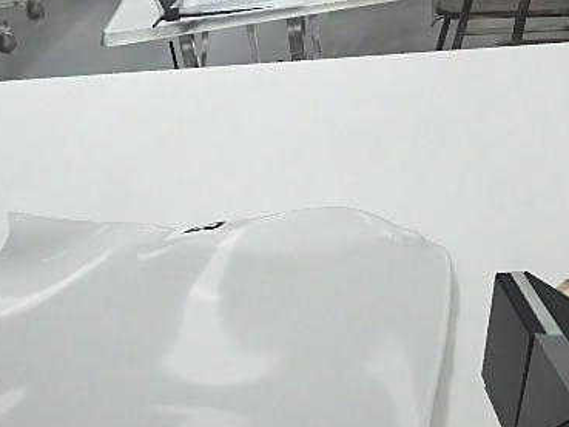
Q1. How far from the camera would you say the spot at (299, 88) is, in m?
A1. 0.593

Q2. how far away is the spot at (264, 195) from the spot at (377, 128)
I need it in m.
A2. 0.121

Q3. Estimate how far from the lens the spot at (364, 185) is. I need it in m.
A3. 0.445

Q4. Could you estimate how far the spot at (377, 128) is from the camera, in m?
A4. 0.510

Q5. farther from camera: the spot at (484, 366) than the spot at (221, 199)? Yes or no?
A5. No

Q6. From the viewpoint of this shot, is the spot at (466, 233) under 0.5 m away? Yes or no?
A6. Yes

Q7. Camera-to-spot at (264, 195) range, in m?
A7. 0.452

